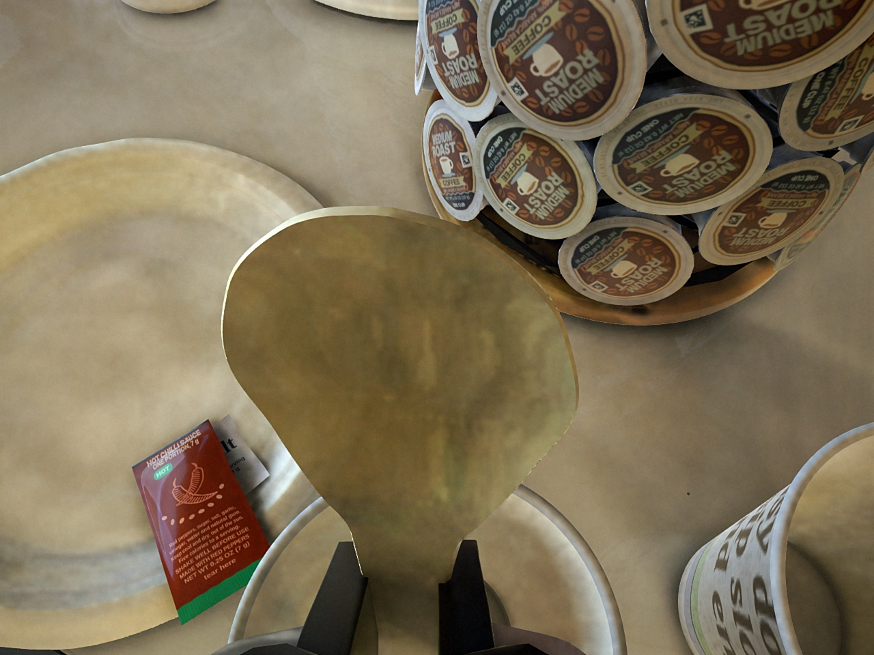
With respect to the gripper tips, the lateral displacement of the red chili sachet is 8 centimetres left.
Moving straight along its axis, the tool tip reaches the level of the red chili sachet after 12 centimetres.
